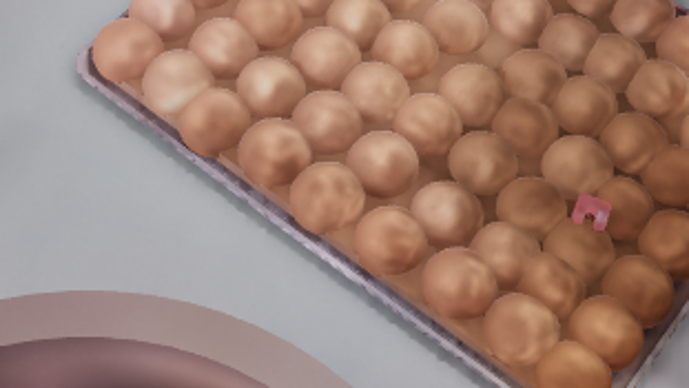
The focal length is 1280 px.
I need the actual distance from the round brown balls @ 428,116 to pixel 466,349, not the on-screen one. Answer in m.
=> 0.161
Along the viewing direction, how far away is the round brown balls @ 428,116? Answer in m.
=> 0.879
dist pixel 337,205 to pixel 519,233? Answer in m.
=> 0.122
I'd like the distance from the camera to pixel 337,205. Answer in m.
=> 0.849
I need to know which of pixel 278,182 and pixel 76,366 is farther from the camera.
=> pixel 278,182
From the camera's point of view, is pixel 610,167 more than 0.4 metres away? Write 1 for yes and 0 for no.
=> 1
